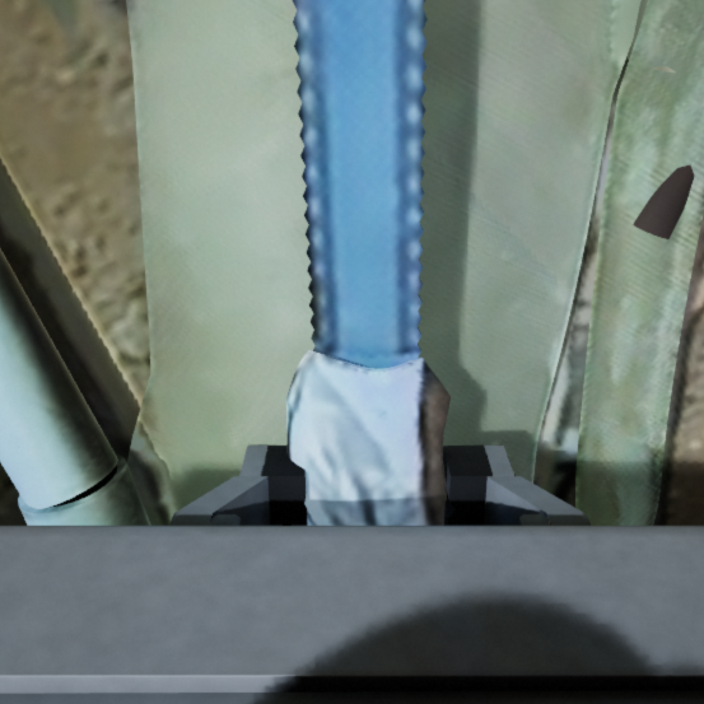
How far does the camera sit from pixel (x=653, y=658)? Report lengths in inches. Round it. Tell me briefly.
The camera is 4 inches from pixel (x=653, y=658).
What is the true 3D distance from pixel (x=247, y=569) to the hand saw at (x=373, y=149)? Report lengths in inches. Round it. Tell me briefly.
Close to 3 inches.
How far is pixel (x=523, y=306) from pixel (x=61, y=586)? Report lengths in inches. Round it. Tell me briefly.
Roughly 6 inches.
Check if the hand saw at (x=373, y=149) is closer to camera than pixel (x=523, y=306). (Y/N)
Y.
